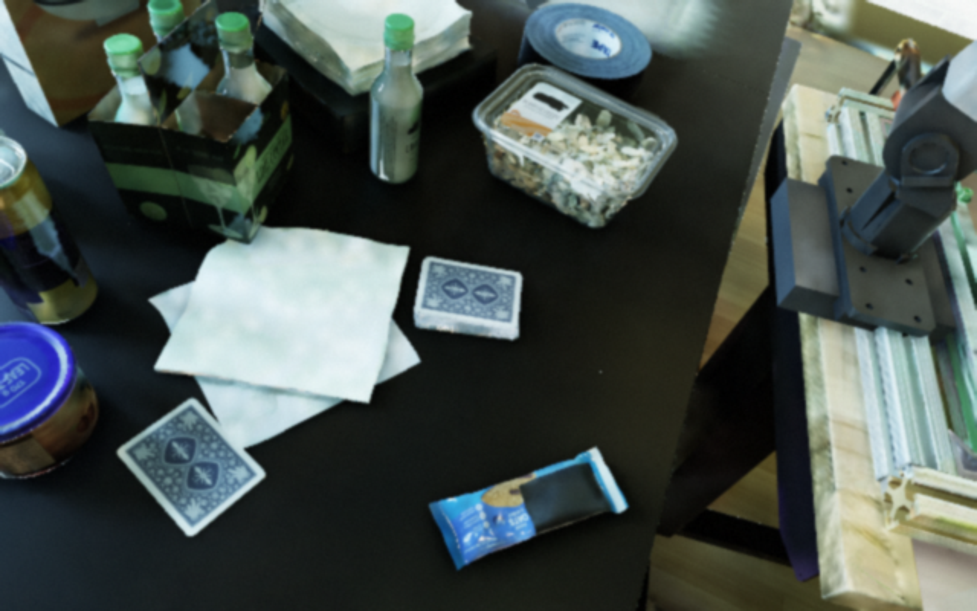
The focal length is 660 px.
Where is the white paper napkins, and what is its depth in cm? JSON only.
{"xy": [321, 304], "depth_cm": 56.3}
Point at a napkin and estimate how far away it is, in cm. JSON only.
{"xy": [257, 411], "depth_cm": 50.7}
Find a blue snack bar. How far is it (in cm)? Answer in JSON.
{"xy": [481, 514], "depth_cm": 47.0}
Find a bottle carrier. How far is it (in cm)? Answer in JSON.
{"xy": [174, 179], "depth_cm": 55.3}
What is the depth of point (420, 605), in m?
0.445
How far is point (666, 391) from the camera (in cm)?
57.5
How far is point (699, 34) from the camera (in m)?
0.934
